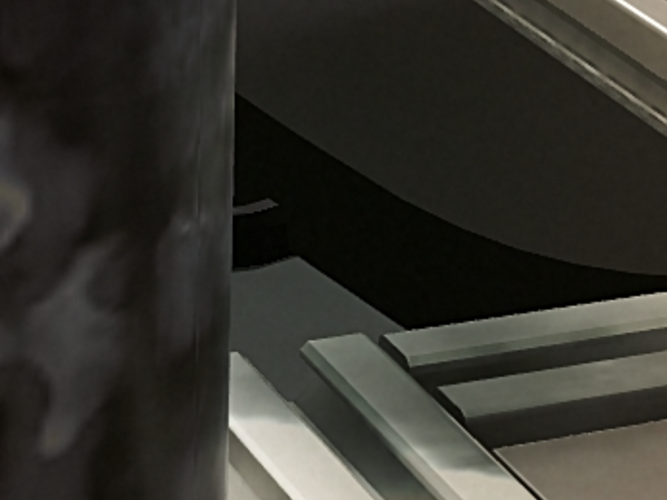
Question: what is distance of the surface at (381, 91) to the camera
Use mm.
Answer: 1431 millimeters

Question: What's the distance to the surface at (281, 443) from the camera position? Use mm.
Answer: 431 millimeters

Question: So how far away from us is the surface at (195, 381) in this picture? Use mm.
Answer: 346 millimeters

